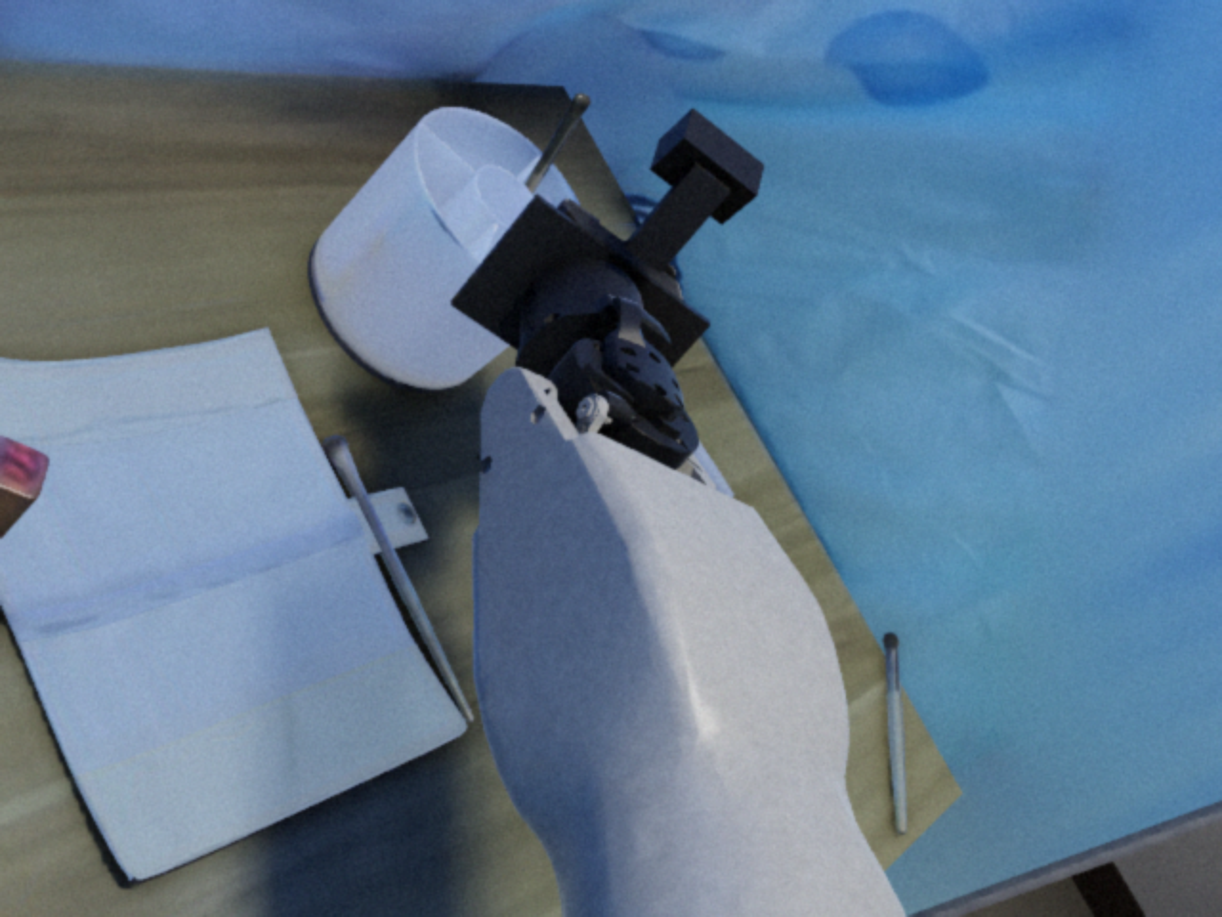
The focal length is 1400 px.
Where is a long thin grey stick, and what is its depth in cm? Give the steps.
Pixel: (405, 587)
Endpoints: (330, 436), (472, 721)
Apparent span = sqrt((472 - 330)^2 + (721 - 436)^2) = 318 px
Actual span ≈ 16.2 cm
Depth = focal length * actual span / apparent span = 1400 * 16.2 / 318 = 71.3 cm
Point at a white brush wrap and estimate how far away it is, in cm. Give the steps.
Pixel: (300, 684)
Endpoints: (87, 359), (299, 813)
Apparent span = sqrt((299 - 87)^2 + (813 - 359)^2) = 501 px
Actual span ≈ 22.5 cm
Depth = focal length * actual span / apparent span = 1400 * 22.5 / 501 = 62.9 cm
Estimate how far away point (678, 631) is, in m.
0.413
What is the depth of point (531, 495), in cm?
48.1
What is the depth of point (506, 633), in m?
0.464
